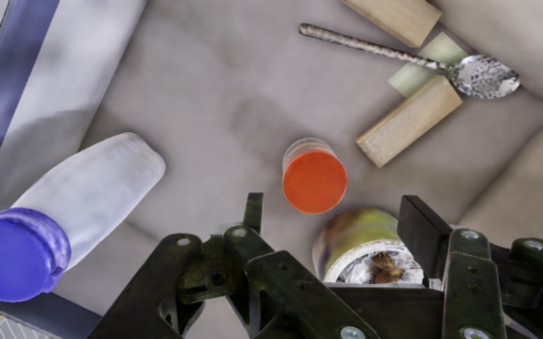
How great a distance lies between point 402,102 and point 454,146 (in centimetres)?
5.8

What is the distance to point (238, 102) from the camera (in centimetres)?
25.6

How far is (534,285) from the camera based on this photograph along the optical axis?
112 millimetres

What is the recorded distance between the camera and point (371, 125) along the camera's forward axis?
0.264 meters

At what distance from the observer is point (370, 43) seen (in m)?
0.240

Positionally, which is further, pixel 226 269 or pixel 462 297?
pixel 226 269

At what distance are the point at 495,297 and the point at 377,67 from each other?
20.1cm

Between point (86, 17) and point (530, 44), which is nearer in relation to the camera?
point (86, 17)

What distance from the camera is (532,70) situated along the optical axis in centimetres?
22.6

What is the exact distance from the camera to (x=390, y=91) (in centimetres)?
25.6

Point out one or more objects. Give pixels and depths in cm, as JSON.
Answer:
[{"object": "almond", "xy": [383, 261], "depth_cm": 25.0}, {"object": "white bottle", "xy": [69, 187], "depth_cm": 16.6}]

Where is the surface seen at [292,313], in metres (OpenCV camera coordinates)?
(0.005, 0.034, 0.079)

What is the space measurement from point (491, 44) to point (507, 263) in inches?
7.01

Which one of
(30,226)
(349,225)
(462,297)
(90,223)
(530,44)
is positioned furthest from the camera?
(349,225)

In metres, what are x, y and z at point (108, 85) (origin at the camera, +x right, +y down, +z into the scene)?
(-0.121, -0.063, 0.250)

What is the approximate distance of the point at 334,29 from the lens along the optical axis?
0.793ft

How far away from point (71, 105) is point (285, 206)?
17.1 centimetres

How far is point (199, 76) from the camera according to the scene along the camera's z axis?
250 millimetres
